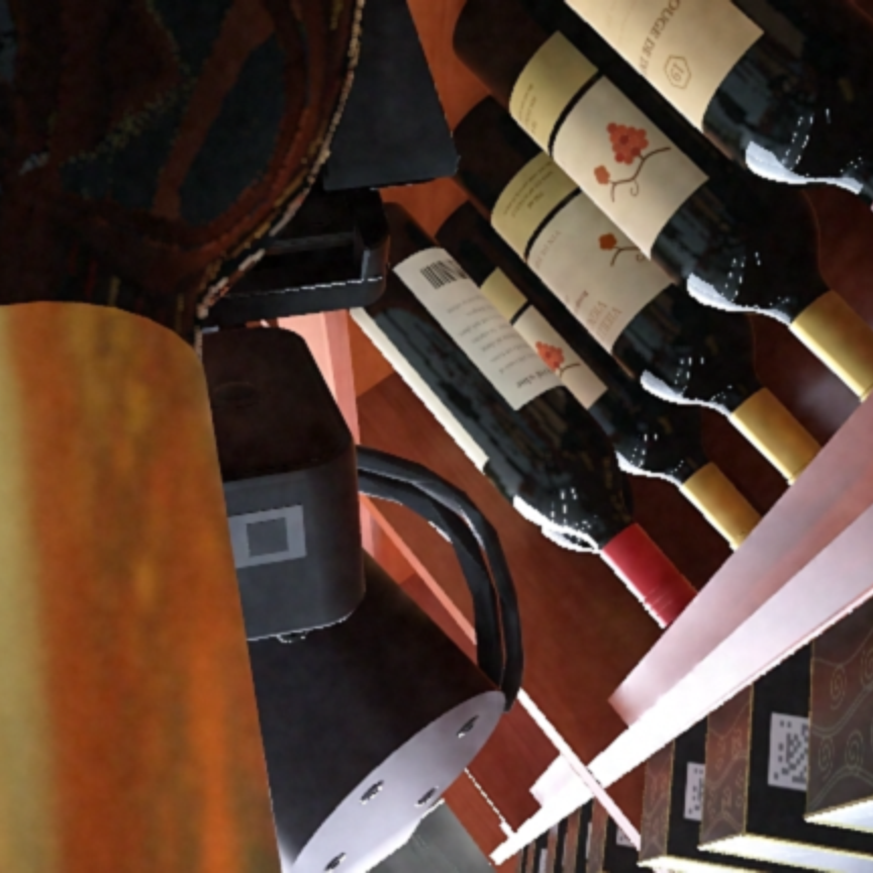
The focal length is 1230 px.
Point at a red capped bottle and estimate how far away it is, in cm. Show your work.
Position in the image: (500, 407)
Opposite edges: (473, 462), (563, 382)
Size in pixels = sqrt((563 - 473)^2 + (462 - 382)^2) = 120 px
Actual size ≈ 7.0 cm
Distance = focal length * actual size / size in pixels = 1230 * 7.0 / 120 = 71.8 cm
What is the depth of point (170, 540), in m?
0.083
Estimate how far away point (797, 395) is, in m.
0.800
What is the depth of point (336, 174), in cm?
17.9
